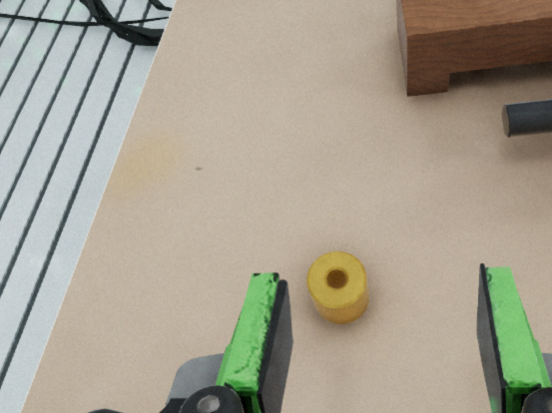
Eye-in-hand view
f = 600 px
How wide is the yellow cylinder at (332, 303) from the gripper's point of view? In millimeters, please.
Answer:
About 25 millimeters
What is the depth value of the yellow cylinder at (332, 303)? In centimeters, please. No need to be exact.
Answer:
About 25 centimeters
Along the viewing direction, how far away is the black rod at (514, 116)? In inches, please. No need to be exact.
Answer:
About 11 inches
